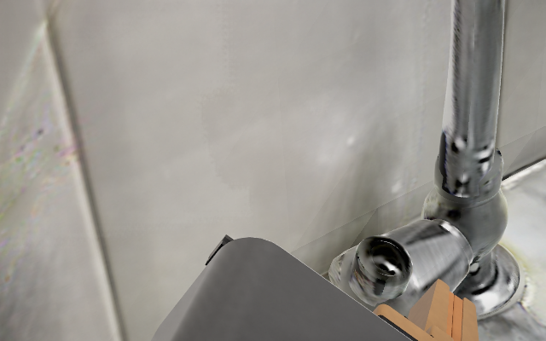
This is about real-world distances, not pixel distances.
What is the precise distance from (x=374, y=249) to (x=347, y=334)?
0.21m

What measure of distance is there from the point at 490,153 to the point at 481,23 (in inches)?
2.59

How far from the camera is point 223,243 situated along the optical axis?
0.26 metres

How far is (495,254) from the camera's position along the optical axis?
1.737 feet

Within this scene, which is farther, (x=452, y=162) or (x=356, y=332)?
(x=452, y=162)

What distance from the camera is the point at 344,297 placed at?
0.848ft

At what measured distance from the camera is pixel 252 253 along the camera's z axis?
0.825 feet

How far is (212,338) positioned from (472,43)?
247 millimetres

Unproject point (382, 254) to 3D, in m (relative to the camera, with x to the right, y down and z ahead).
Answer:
(0.043, 0.033, 0.453)

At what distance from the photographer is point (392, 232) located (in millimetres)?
479

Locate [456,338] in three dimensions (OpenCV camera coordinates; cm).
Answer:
(5.0, 4.6, 31.5)

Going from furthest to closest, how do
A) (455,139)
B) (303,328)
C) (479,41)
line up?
(455,139)
(479,41)
(303,328)

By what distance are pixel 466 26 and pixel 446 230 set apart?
0.309 ft

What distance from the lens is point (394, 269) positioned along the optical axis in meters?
0.45

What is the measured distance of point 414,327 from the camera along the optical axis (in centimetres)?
27.6

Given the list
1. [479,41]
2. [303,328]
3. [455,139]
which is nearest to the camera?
[303,328]

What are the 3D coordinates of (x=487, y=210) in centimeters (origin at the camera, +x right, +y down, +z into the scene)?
(9.1, 1.7, 49.0)

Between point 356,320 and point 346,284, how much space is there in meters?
0.21

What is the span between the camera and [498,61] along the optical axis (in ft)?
1.46

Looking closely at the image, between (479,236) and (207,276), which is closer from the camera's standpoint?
(207,276)

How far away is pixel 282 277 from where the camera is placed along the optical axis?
0.25 metres

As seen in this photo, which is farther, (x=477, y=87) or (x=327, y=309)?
(x=477, y=87)
